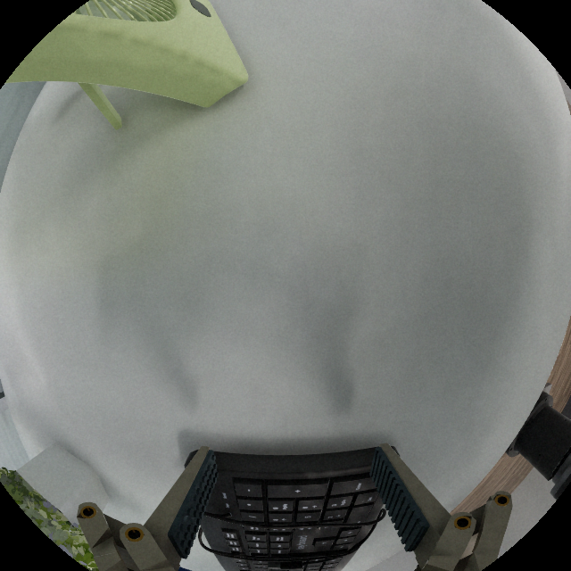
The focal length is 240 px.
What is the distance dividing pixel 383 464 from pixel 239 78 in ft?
0.643

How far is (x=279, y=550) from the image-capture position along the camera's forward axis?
0.117m

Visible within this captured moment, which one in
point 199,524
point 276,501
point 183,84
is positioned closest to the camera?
point 199,524

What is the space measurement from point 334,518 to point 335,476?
5.5cm

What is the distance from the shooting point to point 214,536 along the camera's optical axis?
11.7 centimetres

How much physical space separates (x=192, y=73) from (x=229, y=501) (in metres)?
0.239

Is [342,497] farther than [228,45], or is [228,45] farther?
[342,497]

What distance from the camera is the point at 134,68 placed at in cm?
5.2

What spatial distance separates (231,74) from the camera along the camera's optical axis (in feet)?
0.266

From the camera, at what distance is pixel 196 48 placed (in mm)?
62

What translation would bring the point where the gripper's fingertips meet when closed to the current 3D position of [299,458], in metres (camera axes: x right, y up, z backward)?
(0.003, -0.016, -0.013)

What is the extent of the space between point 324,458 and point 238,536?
11.9 cm

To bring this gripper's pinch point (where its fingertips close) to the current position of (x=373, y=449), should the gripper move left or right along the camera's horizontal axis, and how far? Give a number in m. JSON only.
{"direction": "right", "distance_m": 0.051}

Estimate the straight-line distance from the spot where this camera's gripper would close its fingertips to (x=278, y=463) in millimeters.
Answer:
20

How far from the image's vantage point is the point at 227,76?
0.081 metres

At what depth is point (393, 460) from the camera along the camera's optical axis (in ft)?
0.253

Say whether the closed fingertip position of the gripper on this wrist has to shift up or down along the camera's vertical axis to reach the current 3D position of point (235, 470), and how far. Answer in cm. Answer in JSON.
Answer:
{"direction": "down", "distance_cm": 1.7}

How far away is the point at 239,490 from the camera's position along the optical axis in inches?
4.06

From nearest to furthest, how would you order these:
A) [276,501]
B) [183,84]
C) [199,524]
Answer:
[199,524], [183,84], [276,501]

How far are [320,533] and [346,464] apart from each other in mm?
98

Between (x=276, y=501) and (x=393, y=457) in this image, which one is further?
(x=276, y=501)

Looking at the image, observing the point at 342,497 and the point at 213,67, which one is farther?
the point at 342,497

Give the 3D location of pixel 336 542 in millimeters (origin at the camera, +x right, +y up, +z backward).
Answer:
(45, -226, -117)

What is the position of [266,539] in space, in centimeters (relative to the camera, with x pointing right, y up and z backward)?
(-1.6, -20.6, -11.4)

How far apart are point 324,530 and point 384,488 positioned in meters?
0.116

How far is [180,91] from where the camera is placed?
79 millimetres

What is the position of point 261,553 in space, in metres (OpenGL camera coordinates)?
(-0.023, -0.255, -0.121)
